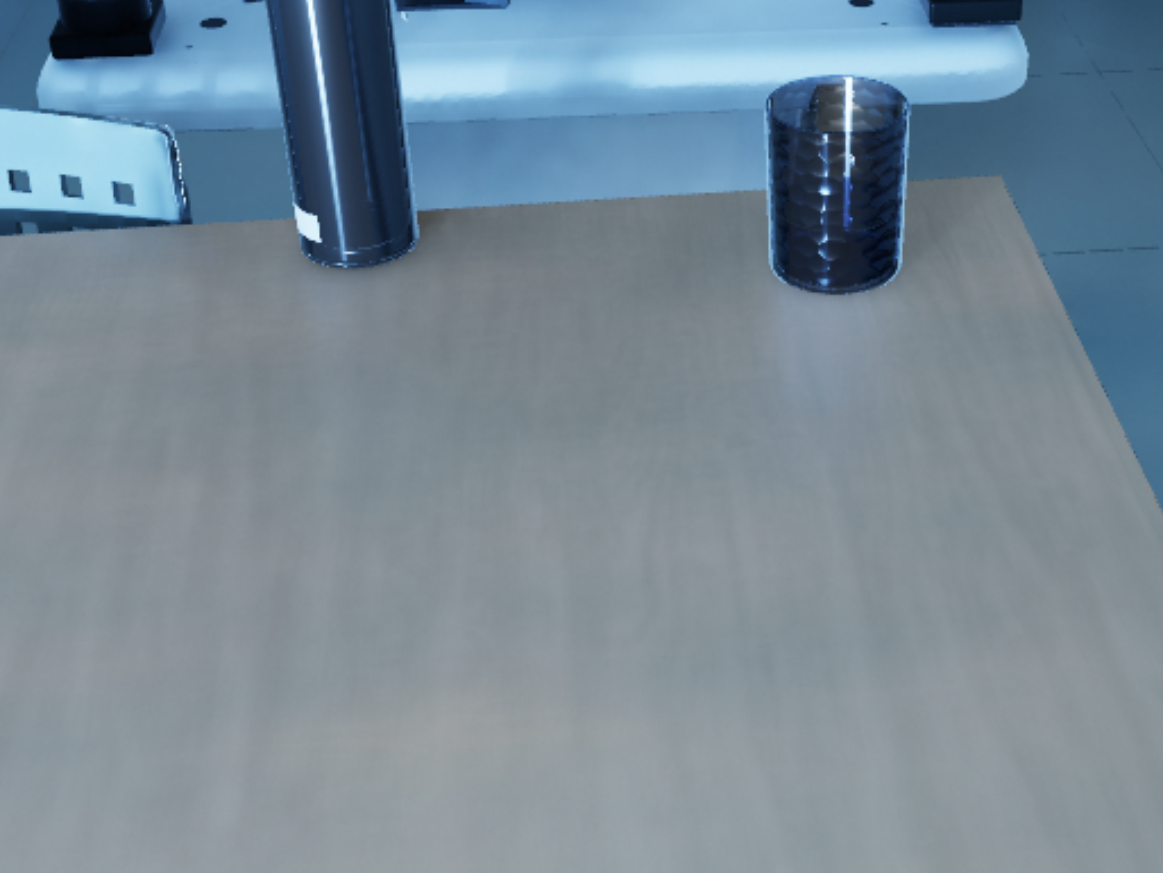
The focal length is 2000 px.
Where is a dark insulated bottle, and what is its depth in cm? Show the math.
Pixel: (325, 141)
Edge pixels: (281, 109), (403, 95)
Span in the image = √((403 − 281)² + (109 − 95)²) = 123 px
Real span ≈ 6.5 cm
Distance from the camera = focal length × real span / span in the image = 2000 × 6.5 / 123 = 105.7 cm
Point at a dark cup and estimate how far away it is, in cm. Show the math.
Pixel: (817, 119)
Edge pixels: (836, 74), (836, 294)
Span in the image = 294 − 74 = 220 px
Real span ≈ 12.3 cm
Distance from the camera = focal length × real span / span in the image = 2000 × 12.3 / 220 = 111.8 cm
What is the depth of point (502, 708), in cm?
80.2
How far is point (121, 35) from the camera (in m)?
1.374
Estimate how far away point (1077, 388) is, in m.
1.008
